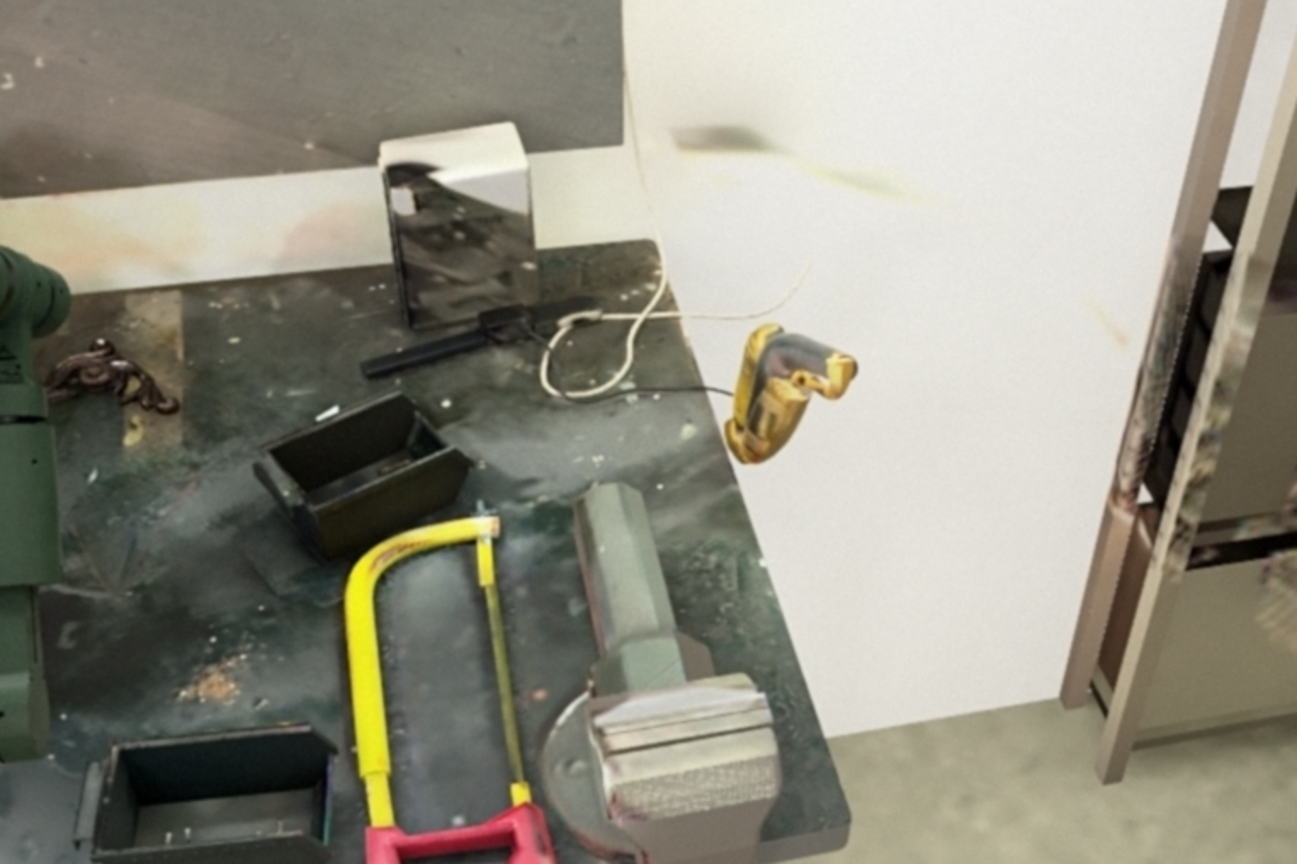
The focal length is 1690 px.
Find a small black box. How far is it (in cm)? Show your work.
Pixel: (376, 424)
Endpoints: (336, 411), (393, 532)
Apparent size = √((393 - 336)² + (532 - 411)²) = 134 px
Physical size ≈ 12.3 cm
Depth = focal length × physical size / apparent size = 1690 × 12.3 / 134 = 155.1 cm
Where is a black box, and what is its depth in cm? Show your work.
Pixel: (254, 771)
Endpoints: (74, 827), (332, 802)
Apparent size = √((332 - 74)² + (827 - 802)²) = 259 px
Physical size ≈ 17.9 cm
Depth = focal length × physical size / apparent size = 1690 × 17.9 / 259 = 116.8 cm
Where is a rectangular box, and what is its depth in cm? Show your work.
Pixel: (454, 274)
Endpoints: (389, 236), (533, 216)
Apparent size = √((533 - 389)² + (236 - 216)²) = 145 px
Physical size ≈ 14.4 cm
Depth = focal length × physical size / apparent size = 1690 × 14.4 / 145 = 167.8 cm
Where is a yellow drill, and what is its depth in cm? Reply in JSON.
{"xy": [777, 397], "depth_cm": 156.0}
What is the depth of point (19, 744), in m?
1.130
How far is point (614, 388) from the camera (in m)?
1.713
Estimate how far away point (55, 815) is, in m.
1.287
